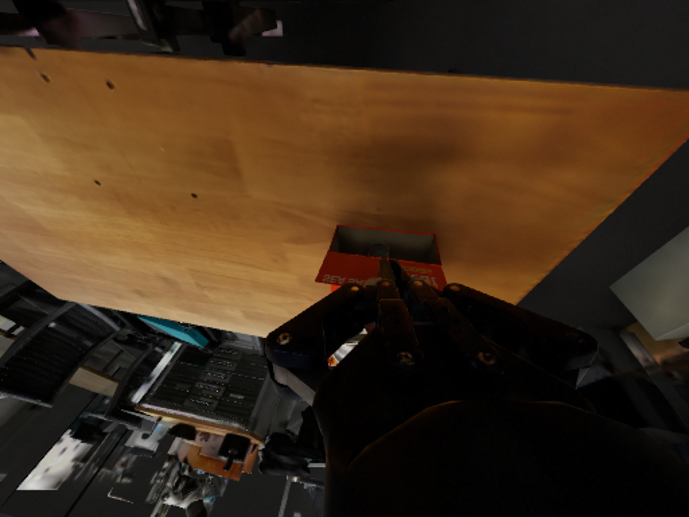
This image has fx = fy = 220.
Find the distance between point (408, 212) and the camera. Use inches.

11.0 inches.

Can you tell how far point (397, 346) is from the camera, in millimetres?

75 millimetres.

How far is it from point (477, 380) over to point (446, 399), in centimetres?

1.2 centimetres.

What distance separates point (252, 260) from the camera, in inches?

15.7 inches.

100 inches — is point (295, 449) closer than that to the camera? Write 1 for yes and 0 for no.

1

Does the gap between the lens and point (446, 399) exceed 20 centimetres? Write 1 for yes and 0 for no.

0

